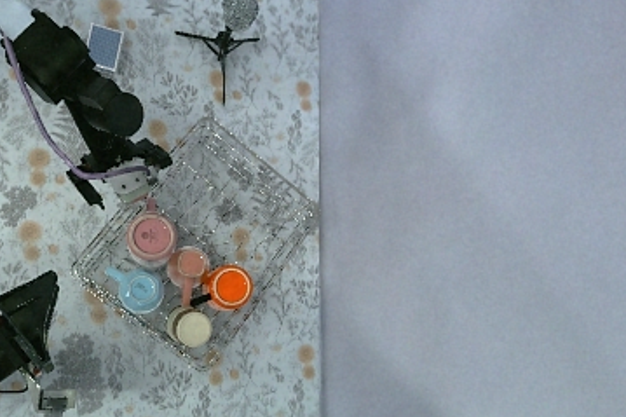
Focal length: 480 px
* **the orange cup at (234,290) width estimate (centimeters):** 9.8
* **width across the pink patterned cup at (149,248) (centimeters):** 8.5
* **far object the pink patterned cup at (149,248) vs the grey microphone at (238,7):** pink patterned cup
* **the orange cup at (234,290) depth (from camera) (centimeters):** 90.5
